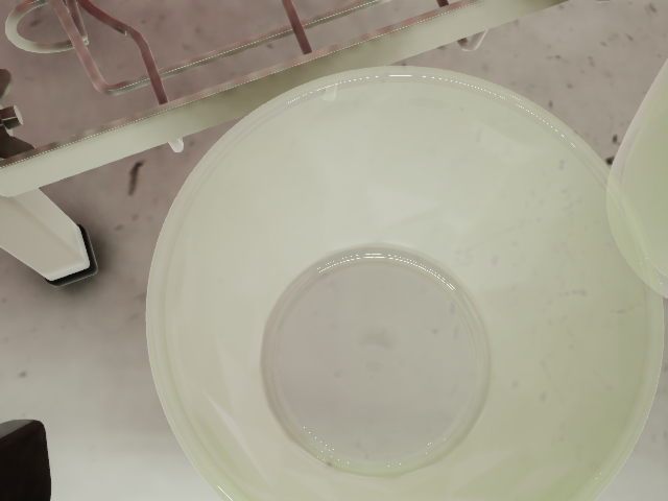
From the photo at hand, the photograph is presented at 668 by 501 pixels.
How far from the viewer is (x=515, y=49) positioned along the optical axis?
23.6 centimetres

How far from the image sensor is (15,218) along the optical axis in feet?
0.552

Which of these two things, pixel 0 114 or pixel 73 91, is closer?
pixel 0 114

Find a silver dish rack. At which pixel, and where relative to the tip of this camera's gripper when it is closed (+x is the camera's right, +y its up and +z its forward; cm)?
(31, 234), offset (-7.4, 3.3, 6.8)

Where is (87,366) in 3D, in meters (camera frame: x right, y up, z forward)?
(-0.066, -0.031, 0.214)

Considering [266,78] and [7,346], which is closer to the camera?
[266,78]

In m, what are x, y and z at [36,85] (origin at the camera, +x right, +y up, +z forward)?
(-0.087, 0.048, 0.233)

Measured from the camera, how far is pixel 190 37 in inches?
9.33

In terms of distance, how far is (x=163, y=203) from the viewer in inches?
8.85

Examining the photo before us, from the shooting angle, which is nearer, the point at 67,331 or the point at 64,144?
the point at 64,144

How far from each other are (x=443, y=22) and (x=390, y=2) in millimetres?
101

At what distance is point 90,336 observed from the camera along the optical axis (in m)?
0.216

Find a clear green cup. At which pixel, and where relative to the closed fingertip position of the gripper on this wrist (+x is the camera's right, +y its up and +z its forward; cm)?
(483,241), offset (2.8, 3.2, 7.3)

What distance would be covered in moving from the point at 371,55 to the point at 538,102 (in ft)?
0.331

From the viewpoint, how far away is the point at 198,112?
142 mm

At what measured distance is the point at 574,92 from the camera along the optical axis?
233 millimetres

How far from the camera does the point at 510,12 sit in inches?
5.95

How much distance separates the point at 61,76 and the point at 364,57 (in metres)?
0.123
